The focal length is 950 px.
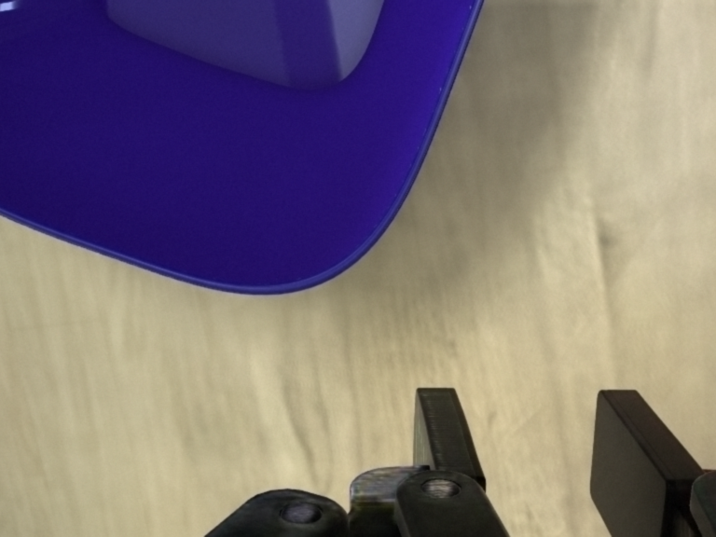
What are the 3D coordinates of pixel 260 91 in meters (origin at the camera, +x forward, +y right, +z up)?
(0.309, -0.032, 0.058)

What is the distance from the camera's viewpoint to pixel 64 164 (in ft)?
0.92

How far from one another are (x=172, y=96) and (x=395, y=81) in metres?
0.08

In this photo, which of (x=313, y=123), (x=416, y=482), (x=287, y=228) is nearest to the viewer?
(x=416, y=482)

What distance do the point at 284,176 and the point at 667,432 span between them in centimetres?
16.0

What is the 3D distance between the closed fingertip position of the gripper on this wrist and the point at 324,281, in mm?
77

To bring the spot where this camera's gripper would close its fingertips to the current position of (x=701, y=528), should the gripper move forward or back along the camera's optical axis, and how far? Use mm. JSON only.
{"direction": "back", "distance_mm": 50}

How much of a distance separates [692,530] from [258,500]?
5.8 cm

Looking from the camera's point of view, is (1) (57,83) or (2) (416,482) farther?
(1) (57,83)

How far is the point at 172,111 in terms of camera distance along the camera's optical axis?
302 mm

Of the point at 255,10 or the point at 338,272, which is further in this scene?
the point at 255,10

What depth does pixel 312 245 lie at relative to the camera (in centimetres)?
25.1

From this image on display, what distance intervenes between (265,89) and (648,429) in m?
0.20

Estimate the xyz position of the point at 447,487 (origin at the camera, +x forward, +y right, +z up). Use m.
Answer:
(0.123, 0.012, -0.028)

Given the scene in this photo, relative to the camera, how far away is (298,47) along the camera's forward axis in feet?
1.01

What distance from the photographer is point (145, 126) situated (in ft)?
0.97

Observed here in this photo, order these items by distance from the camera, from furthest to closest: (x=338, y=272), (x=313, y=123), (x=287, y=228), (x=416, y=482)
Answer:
1. (x=313, y=123)
2. (x=287, y=228)
3. (x=338, y=272)
4. (x=416, y=482)

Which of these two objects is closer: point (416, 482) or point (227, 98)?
point (416, 482)

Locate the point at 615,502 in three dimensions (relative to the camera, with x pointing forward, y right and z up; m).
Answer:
(0.156, 0.043, -0.039)

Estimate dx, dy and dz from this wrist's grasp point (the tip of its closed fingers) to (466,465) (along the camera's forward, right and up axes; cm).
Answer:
(-3.6, -1.4, 0.3)

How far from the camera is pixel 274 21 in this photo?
307 millimetres

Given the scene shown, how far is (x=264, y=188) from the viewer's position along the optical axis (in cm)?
27.8

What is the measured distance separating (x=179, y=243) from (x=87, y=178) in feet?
0.13

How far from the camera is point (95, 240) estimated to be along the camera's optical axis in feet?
0.83

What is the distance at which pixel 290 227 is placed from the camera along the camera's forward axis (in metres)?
0.26

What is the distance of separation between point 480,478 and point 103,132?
0.655ft
